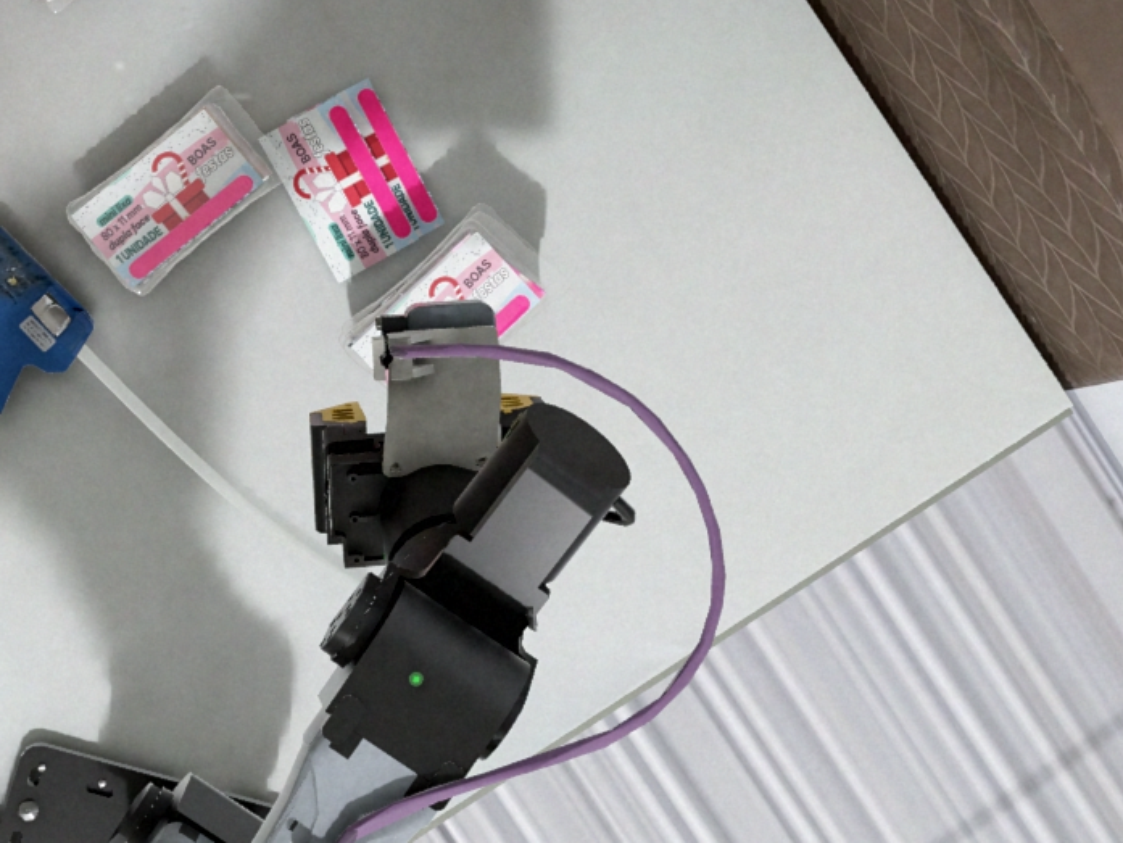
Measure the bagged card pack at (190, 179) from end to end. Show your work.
Physical size ≈ 10.9 cm
Edges: (98, 256), (257, 125)
Apparent size = √((257 - 98)² + (256 - 125)²) = 206 px
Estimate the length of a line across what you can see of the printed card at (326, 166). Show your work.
Physical size ≈ 9.0 cm
Edges: (298, 116), (378, 260)
Apparent size = √((378 - 298)² + (260 - 116)²) = 165 px
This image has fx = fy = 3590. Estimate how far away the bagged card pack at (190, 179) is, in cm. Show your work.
Depth = focal length · physical size / apparent size = 3590 · 10.9 / 206 = 190.0 cm
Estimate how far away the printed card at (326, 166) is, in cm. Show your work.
Depth = focal length · physical size / apparent size = 3590 · 9.0 / 165 = 195.8 cm
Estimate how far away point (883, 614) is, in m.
2.81
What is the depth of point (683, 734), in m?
2.78
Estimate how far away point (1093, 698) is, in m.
2.84
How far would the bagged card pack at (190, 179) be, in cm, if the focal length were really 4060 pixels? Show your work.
Depth = focal length · physical size / apparent size = 4060 · 10.9 / 206 = 214.8 cm
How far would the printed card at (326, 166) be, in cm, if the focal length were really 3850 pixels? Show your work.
Depth = focal length · physical size / apparent size = 3850 · 9.0 / 165 = 210.0 cm
